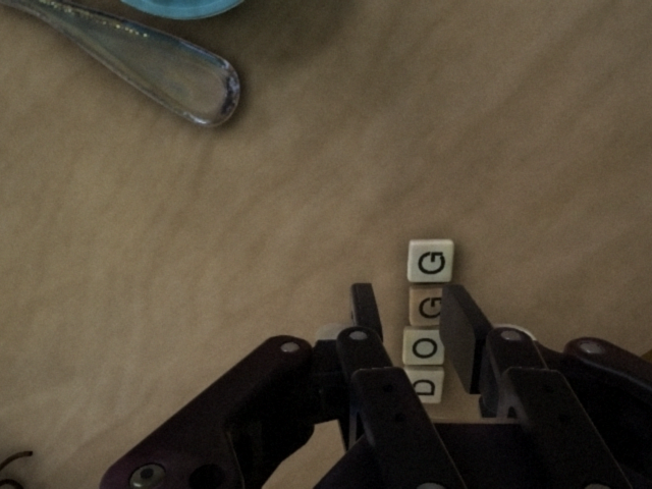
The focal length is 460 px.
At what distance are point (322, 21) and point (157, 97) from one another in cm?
6.8

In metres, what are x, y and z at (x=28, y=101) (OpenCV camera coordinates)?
(-0.117, -0.056, 0.182)

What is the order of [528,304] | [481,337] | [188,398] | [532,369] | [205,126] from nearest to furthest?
[532,369], [481,337], [205,126], [528,304], [188,398]

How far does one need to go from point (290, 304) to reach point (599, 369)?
0.129 meters

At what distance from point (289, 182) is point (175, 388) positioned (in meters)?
0.120

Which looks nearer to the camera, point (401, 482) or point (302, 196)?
point (401, 482)

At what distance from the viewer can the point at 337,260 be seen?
7.99 inches

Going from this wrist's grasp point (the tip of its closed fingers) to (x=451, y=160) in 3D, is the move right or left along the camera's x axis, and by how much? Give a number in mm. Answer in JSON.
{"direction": "right", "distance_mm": 22}

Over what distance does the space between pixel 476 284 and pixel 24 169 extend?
0.652 ft

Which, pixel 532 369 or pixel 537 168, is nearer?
pixel 532 369

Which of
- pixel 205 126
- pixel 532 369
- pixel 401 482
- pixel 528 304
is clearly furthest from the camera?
pixel 528 304

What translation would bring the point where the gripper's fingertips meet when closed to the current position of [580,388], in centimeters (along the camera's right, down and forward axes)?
(3.4, 1.3, -5.5)

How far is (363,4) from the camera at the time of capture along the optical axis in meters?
0.168

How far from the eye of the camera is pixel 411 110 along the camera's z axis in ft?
0.591

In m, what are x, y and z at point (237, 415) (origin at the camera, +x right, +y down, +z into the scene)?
(-0.018, 0.035, 0.094)

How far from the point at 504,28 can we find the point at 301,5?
0.075 m

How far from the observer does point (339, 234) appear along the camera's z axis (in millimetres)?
199

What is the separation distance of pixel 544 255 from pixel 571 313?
0.033 metres

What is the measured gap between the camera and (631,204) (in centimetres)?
19.2

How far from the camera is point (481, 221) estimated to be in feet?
0.641

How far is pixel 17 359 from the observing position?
0.224 m

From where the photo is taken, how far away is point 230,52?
0.174m

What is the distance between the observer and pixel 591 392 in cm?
11.5

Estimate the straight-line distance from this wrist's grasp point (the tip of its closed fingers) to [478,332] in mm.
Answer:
41

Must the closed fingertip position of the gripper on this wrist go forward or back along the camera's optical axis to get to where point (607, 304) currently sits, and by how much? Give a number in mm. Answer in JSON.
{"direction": "forward", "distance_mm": 38}

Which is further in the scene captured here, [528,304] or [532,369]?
[528,304]

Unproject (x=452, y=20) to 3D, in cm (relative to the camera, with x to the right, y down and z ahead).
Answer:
(4.7, -8.2, 16.9)
